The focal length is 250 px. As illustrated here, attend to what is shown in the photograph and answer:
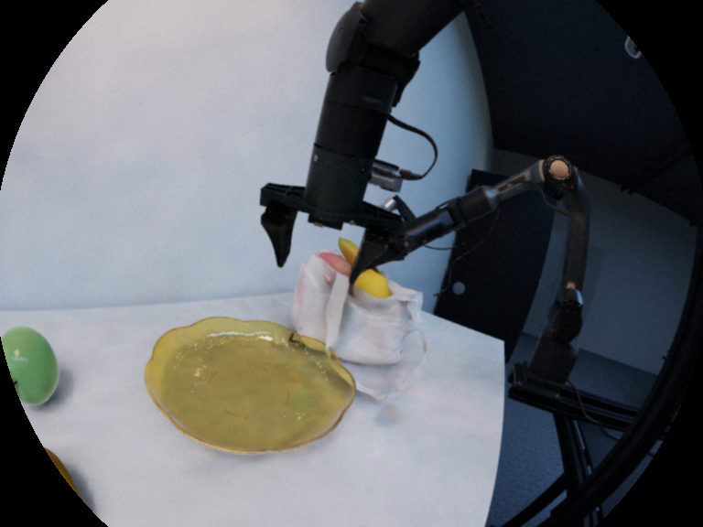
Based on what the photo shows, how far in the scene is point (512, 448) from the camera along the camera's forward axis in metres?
0.950

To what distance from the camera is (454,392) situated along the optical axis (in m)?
0.351

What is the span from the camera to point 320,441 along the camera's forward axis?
213 mm

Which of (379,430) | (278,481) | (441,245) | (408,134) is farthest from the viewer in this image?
(441,245)

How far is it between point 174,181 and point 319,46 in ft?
1.635

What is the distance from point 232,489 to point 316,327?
0.928 ft

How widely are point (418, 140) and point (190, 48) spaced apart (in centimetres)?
105.4

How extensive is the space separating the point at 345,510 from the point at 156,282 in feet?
1.517

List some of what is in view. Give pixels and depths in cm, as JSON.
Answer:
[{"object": "white cloth bag", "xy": [340, 306], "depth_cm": 36.9}, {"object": "amber glass plate", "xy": [276, 383], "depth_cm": 28.5}]

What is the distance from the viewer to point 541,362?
1.155 feet

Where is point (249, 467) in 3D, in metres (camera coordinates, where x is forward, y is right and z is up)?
(0.155, -0.091, -0.182)

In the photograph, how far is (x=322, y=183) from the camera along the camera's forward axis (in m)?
0.199

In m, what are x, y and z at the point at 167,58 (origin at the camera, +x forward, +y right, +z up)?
(0.233, -0.316, 0.354)

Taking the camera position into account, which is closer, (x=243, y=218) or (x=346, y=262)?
(x=346, y=262)

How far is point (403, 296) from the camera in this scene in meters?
0.388

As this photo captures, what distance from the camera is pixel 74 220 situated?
8.10 inches

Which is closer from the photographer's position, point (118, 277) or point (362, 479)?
point (362, 479)

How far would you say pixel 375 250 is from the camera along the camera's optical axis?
0.234m
